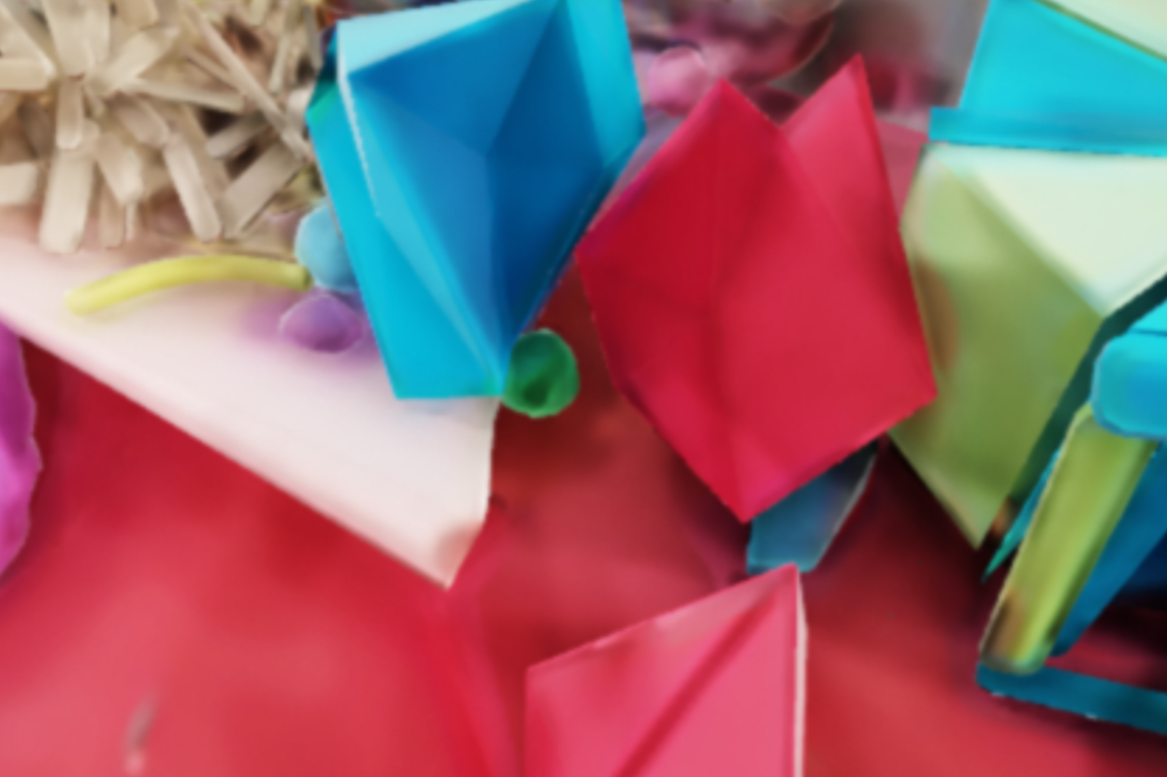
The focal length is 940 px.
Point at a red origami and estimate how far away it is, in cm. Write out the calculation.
Location: (817, 343)
Edges: (704, 95), (794, 490)
Span in the image = √((794 − 704)² + (490 − 95)²) = 405 px
True span ≈ 8.6 cm
Distance = focal length × true span ÷ span in the image = 940 × 8.6 ÷ 405 = 20.0 cm
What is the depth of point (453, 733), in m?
0.218
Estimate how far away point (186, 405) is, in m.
0.225
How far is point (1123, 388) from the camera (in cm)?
14.1
